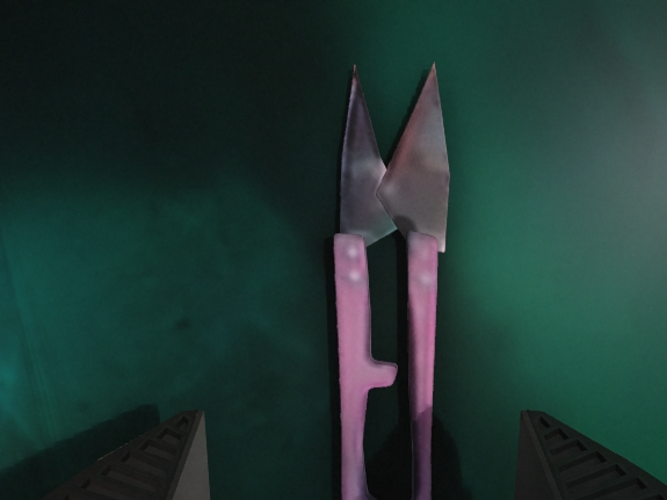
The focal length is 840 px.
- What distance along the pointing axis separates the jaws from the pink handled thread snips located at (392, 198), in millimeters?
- 48 millimeters more.
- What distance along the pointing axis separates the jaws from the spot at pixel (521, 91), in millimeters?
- 62 millimeters more.
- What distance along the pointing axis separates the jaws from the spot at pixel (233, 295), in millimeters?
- 46 millimeters more.
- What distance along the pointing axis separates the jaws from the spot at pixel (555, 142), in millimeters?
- 57 millimeters more.
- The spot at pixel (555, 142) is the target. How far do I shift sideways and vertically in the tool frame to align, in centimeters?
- Shift 4.9 centimeters to the right and 5.4 centimeters up.
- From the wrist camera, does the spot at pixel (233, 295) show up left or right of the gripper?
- Should be left.
